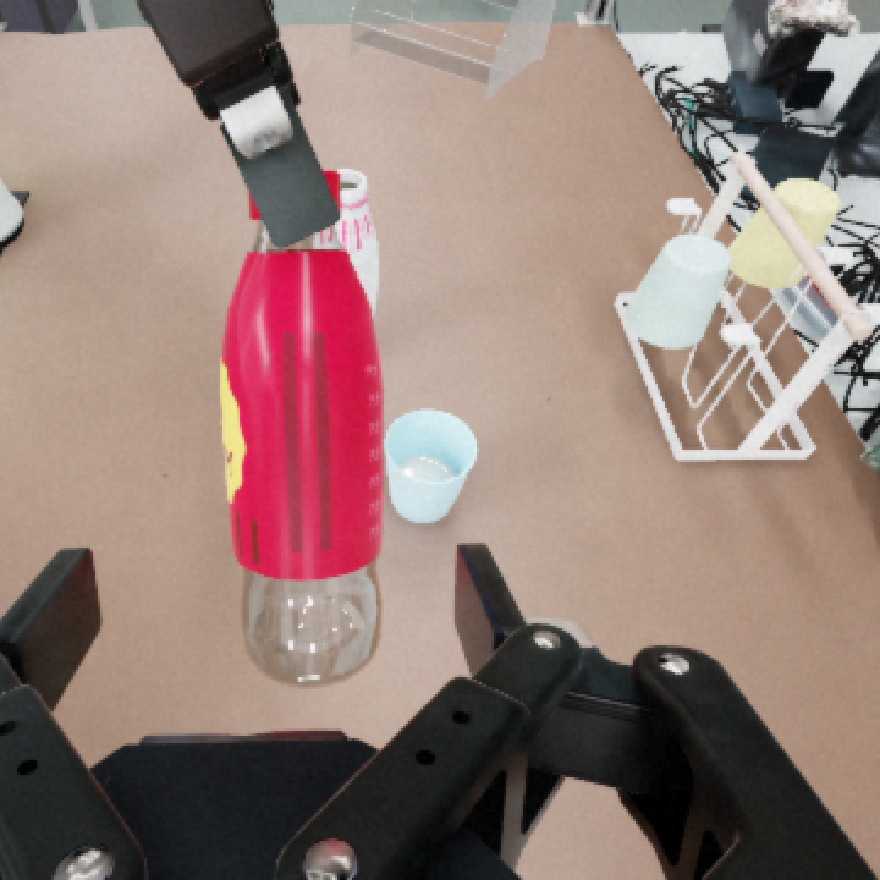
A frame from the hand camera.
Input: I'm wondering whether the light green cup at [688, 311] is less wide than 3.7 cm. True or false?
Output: false
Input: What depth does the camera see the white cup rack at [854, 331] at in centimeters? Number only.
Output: 49.3
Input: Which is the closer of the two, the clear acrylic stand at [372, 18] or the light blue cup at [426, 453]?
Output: light blue cup
